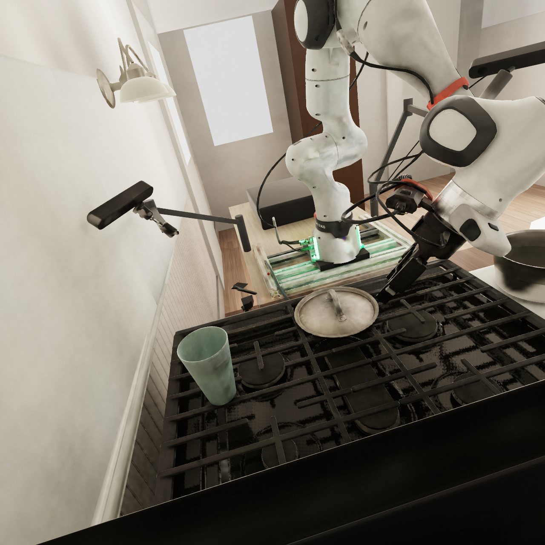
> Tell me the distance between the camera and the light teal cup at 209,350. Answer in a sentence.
From the viewpoint of this photo, the light teal cup at 209,350 is 0.62 metres away.
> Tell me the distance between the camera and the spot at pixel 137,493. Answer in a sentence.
From the viewpoint of this photo, the spot at pixel 137,493 is 0.60 metres away.
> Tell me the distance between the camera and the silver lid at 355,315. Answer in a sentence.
From the viewpoint of this photo, the silver lid at 355,315 is 0.73 metres away.
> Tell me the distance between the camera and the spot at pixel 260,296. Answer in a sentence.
From the viewpoint of this photo, the spot at pixel 260,296 is 1.06 metres away.
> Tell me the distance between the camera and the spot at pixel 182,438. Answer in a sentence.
From the viewpoint of this photo, the spot at pixel 182,438 is 0.56 metres away.
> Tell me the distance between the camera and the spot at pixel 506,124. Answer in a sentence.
From the viewpoint of this photo, the spot at pixel 506,124 is 0.43 metres away.
